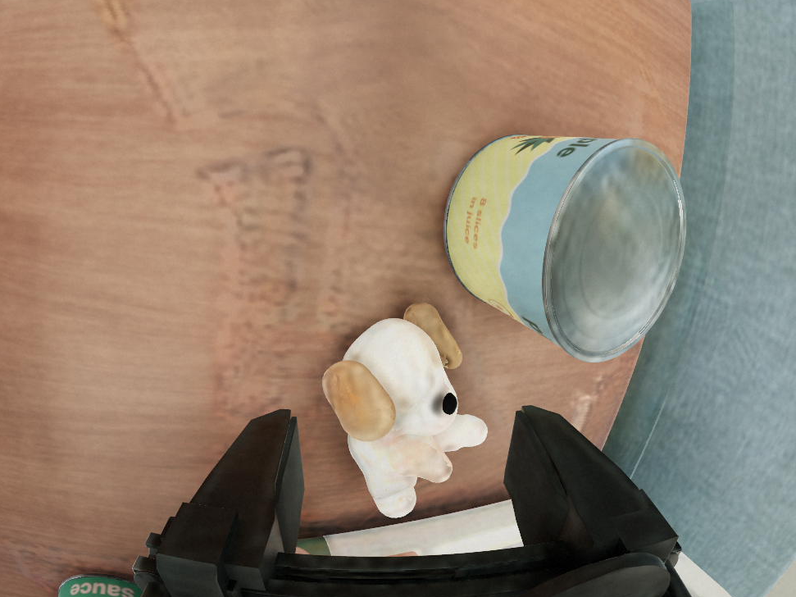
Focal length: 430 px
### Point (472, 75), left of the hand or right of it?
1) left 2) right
2)

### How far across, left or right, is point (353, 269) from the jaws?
0.6 inches to the left

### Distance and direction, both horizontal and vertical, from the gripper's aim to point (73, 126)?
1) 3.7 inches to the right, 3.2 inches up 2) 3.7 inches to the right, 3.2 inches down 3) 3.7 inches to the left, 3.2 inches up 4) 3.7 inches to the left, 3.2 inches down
3)

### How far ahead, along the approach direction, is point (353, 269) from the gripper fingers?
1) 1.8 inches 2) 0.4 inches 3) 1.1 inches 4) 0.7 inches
1)

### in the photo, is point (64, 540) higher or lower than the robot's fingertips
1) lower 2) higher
1)

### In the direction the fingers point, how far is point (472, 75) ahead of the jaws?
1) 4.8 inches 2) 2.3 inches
2)

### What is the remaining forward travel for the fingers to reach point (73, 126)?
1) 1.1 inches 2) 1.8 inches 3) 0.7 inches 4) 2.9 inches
3)

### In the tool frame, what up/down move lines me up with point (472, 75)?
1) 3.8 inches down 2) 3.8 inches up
2)

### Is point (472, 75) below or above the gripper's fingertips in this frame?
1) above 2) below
1)

